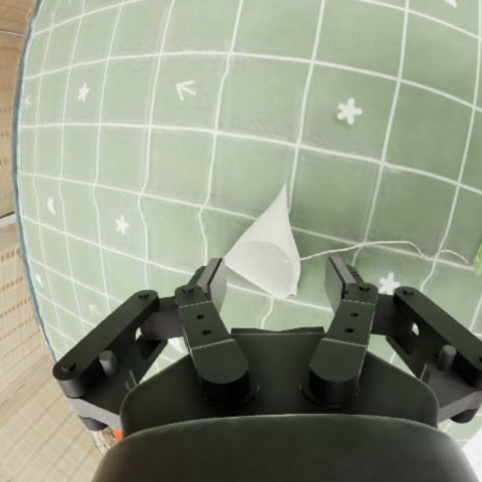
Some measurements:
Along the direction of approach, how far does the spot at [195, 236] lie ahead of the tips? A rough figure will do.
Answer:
around 0.03 m
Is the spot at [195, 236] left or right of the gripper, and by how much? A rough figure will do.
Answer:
0.05 m to the left
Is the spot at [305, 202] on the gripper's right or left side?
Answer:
right
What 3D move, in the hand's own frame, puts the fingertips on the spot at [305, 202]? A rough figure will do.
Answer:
0.02 m to the right, 0.04 m up and 0.02 m forward
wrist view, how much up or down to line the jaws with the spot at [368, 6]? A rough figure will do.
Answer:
0.16 m up
